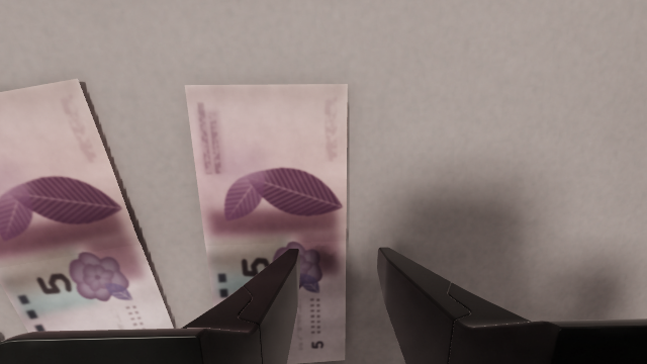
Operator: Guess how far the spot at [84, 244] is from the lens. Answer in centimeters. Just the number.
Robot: 11.8
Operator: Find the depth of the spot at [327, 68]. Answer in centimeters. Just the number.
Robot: 11.0
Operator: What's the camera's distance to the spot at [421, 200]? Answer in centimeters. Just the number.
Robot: 12.6
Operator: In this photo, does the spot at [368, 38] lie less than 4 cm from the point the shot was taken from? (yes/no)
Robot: No.
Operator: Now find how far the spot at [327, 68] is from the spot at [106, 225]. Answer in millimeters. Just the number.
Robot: 113
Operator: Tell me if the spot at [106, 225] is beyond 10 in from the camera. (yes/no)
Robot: No.
